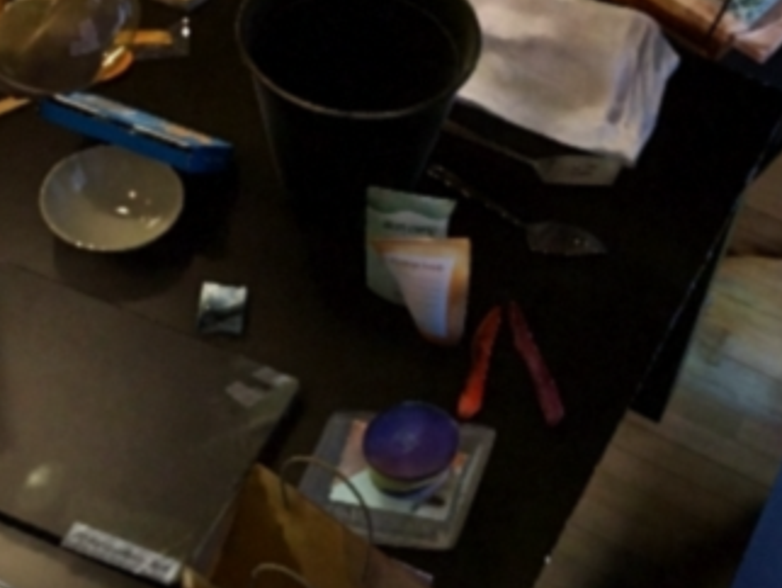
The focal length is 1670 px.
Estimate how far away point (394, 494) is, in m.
1.75
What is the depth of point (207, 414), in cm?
183.9
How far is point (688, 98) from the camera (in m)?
2.33
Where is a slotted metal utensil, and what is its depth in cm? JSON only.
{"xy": [569, 168], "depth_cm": 218.3}
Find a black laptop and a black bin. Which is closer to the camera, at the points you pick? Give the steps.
Black laptop: at (8, 397), depth ≈ 181.5 cm
Black bin: at (333, 76), depth ≈ 211.9 cm
Compare the depths: 181.5 < 211.9
Answer: black laptop
